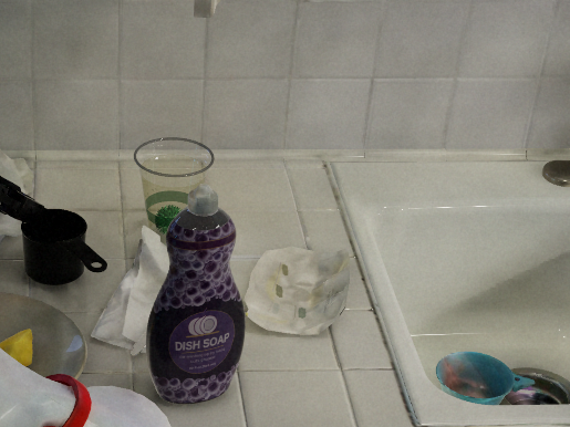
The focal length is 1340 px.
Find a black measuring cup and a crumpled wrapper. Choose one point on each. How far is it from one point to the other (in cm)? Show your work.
Black measuring cup: pixel (45, 259), depth ~ 152.1 cm
Crumpled wrapper: pixel (297, 284), depth ~ 155.9 cm
Difference in the image plane ~ 29.0 cm
Depth difference = 155.9 - 152.1 = 3.8 cm
Straight-line distance = sqrt(difference in the image plane**2 + depth difference**2) = sqrt(29.0**2 + 3.8**2) = 29.2 cm
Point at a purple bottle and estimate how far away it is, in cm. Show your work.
Location: (185, 373)
Edges: (153, 305), (243, 305)
Apparent size = 243 - 153 = 90 px
Actual size ~ 9.1 cm
Depth = focal length * actual size / apparent size = 1340 * 9.1 / 90 = 135.5 cm
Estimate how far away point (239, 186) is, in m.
1.747
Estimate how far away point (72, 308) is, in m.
1.511
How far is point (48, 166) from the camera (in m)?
1.780
